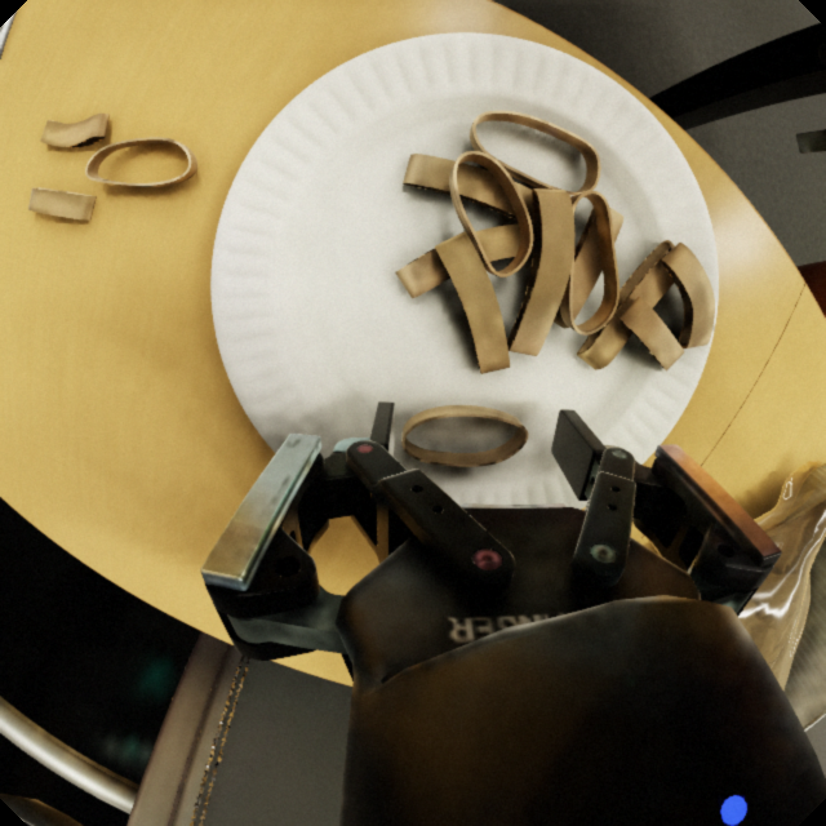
Quick one: lateral offset from the jaws to pixel x=458, y=334 (cm)? Leave out the unit. Positive means right.
Answer: -0.8
What left/right and up/down correction puts pixel x=32, y=213 dead ahead of the jaws (cm)? Leave out the unit. Use signs: + is right and up.
Answer: -25.2, +12.7
How far is pixel x=121, y=474 from the end effector fingertips (cm)? Leave out the unit.
Answer: 21.8
